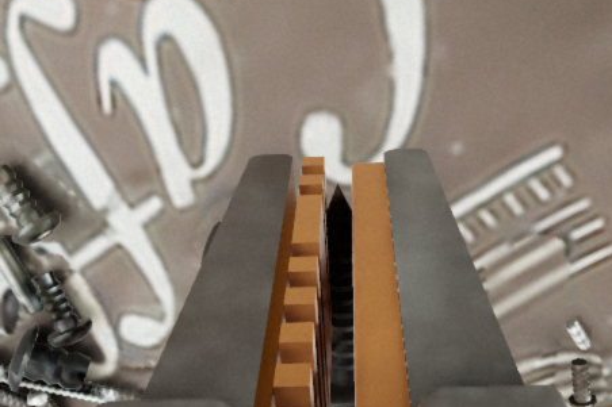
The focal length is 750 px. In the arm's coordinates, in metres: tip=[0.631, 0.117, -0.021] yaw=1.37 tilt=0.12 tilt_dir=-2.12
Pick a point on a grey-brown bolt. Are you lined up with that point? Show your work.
Grey-brown bolt: at (582, 404)
Going straight down, the gripper lands at: (379, 88)
Offset right in the image ≈ 0.036 m
Offset up in the image ≈ -0.057 m
Image right, in the arm's axes = (cos(yaw), sin(yaw)) = (cos(1.37), sin(1.37)) = (0.199, 0.980)
Image up, in the arm's axes = (-sin(yaw), cos(yaw)) = (-0.980, 0.199)
Move = offset right × image right + offset up × image up = 0.036 × (0.199, 0.980) + (-0.057) × (-0.980, 0.199) = (0.063, 0.024) m
Goal = tip + move = (0.631, 0.117) + (0.063, 0.024) = (0.694, 0.141) m
Length of the move = √(0.063² + 0.024²) = 0.067 m
Lined up (within 0.02 m)? 0.067 ≥ 0.02, so no
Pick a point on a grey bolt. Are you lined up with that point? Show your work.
Grey bolt: at (38, 222)
Going straight down, the gripper lands at: (379, 88)
Offset right in the image ≈ -0.057 m
Offset up in the image ≈ -0.020 m
Image right, in the arm's axes = (cos(yaw), sin(yaw)) = (cos(1.37), sin(1.37)) = (0.199, 0.980)
Image up, in the arm's axes = (-sin(yaw), cos(yaw)) = (-0.980, 0.199)
Move = offset right × image right + offset up × image up = -0.057 × (0.199, 0.980) + (-0.020) × (-0.980, 0.199) = (0.008, -0.060) m
Goal = tip + move = (0.631, 0.117) + (0.008, -0.060) = (0.639, 0.057) m
Length of the move = √(0.008² + (-0.060)²) = 0.061 m
Lined up (within 0.02 m)? 0.061 ≥ 0.02, so no
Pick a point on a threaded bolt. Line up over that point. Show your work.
Threaded bolt: at (50, 406)
Going straight down, the gripper lands at: (379, 88)
Offset right in the image ≈ -0.068 m
Offset up in the image ≈ -0.064 m
Image right, in the arm's axes = (cos(yaw), sin(yaw)) = (cos(1.37), sin(1.37)) = (0.199, 0.980)
Image up, in the arm's axes = (-sin(yaw), cos(yaw)) = (-0.980, 0.199)
Move = offset right × image right + offset up × image up = -0.068 × (0.199, 0.980) + (-0.064) × (-0.980, 0.199) = (0.049, -0.079) m
Goal = tip + move = (0.631, 0.117) + (0.049, -0.079) = (0.680, 0.038) m
Length of the move = √(0.049² + (-0.079)²) = 0.093 m
Lined up already (within 0.02 m)? 0.093 ≥ 0.02, so no
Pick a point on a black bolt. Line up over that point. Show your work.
Black bolt: at (33, 368)
Going straight down, the gripper lands at: (379, 88)
Offset right in the image ≈ -0.065 m
Offset up in the image ≈ -0.050 m
Image right, in the arm's axes = (cos(yaw), sin(yaw)) = (cos(1.37), sin(1.37)) = (0.199, 0.980)
Image up, in the arm's axes = (-sin(yaw), cos(yaw)) = (-0.980, 0.199)
Move = offset right × image right + offset up × image up = -0.065 × (0.199, 0.980) + (-0.050) × (-0.980, 0.199) = (0.036, -0.074) m
Goal = tip + move = (0.631, 0.117) + (0.036, -0.074) = (0.667, 0.043) m
Length of the move = √(0.036² + (-0.074)²) = 0.082 m
Lined up already (within 0.02 m)? 0.082 ≥ 0.02, so no
